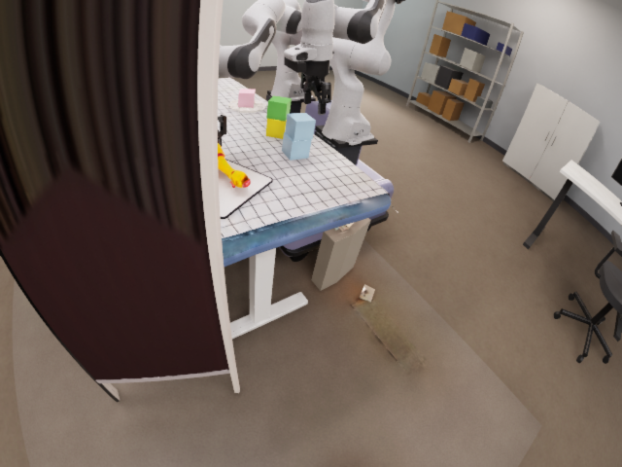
the green block @ (281, 110) camera range (mm): 1021
depth reading for the table @ (302, 226) (mm): 752
the blue cube @ (306, 125) distance to camera (mm): 919
the rubber chicken @ (239, 175) z distance from camera (mm): 770
distance from camera to the spot at pixel (134, 325) (mm): 621
the spot at pixel (266, 37) or the spot at pixel (64, 163) farther away: spot at pixel (266, 37)
